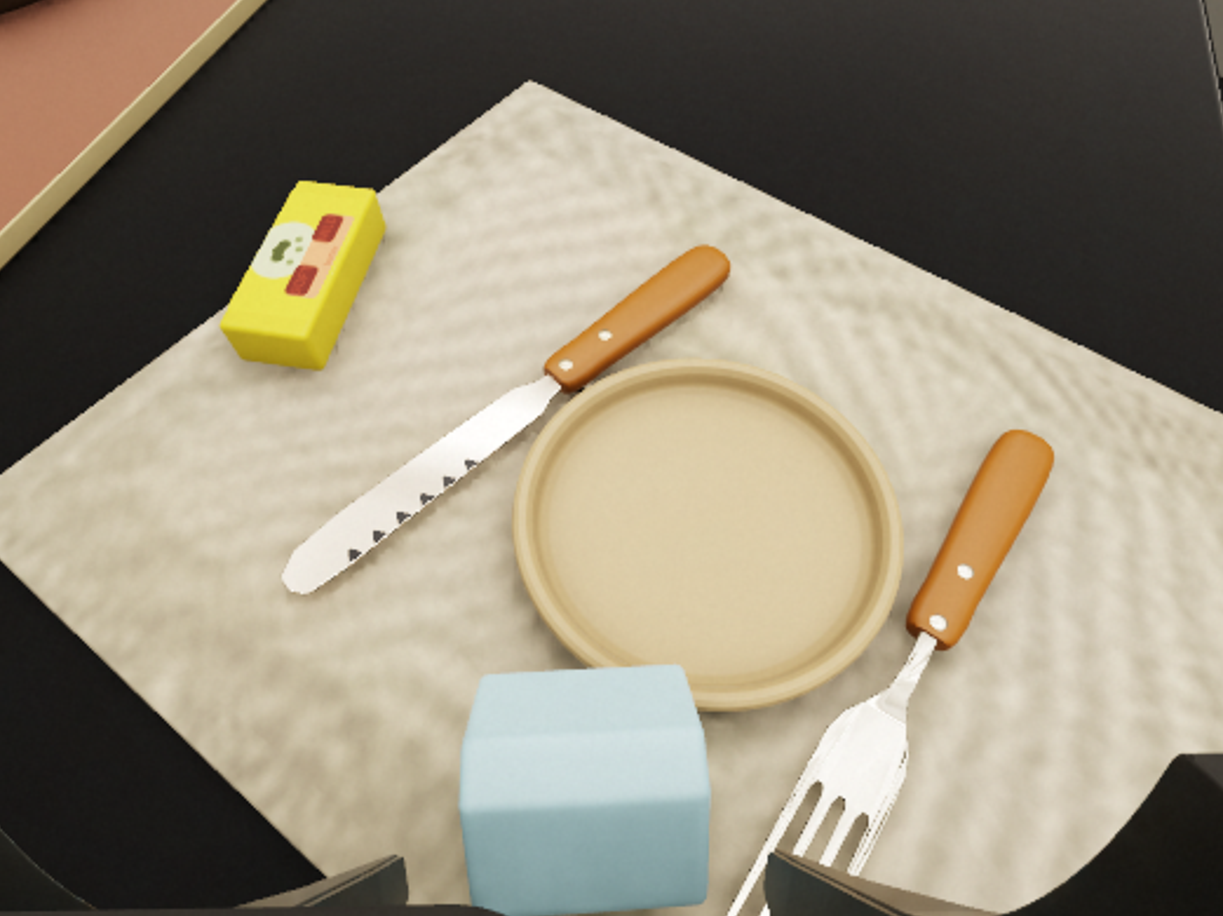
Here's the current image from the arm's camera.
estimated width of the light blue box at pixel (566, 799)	0.05 meters
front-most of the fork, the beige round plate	the fork
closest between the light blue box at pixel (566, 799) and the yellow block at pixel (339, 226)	the light blue box
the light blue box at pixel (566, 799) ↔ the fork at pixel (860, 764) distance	0.11 meters
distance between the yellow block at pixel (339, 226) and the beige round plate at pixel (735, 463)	0.18 meters
